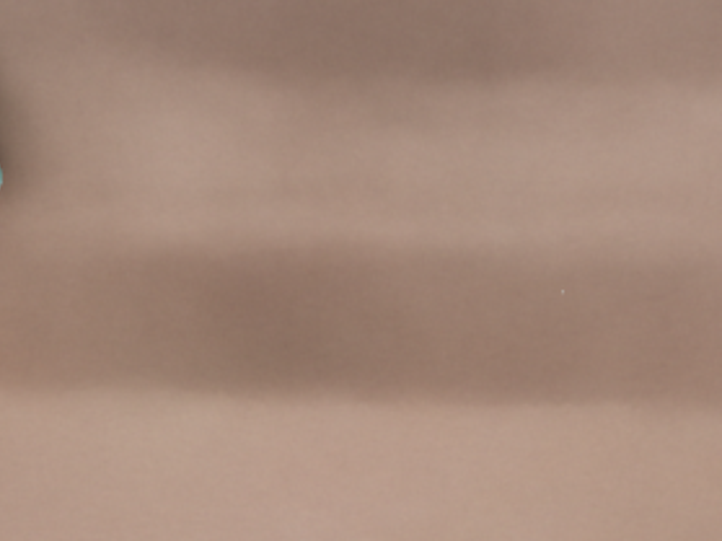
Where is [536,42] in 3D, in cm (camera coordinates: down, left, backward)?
(-3.1, -2.4, -18.6)

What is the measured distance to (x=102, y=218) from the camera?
0.205 metres

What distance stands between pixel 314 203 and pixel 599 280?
0.147 ft

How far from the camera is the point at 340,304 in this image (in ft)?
0.699

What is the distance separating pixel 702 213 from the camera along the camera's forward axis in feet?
0.659

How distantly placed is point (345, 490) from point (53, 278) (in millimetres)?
63

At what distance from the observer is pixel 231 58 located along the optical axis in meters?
0.189

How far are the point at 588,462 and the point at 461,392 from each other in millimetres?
26

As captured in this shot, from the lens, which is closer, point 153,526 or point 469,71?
point 469,71

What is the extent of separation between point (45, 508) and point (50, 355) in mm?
35

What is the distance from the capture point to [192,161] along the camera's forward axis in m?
0.199

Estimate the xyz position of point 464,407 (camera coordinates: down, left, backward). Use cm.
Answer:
(2.2, -1.7, -22.4)

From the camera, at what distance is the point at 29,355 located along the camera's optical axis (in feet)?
0.727

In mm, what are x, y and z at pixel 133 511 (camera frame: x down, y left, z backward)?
(42, 40, -241)

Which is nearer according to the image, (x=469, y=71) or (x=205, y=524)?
(x=469, y=71)

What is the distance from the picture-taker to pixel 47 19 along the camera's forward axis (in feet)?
0.612

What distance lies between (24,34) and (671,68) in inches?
3.50

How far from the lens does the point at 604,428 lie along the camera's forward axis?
0.226 m

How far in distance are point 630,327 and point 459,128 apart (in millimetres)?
45

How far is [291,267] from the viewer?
209mm
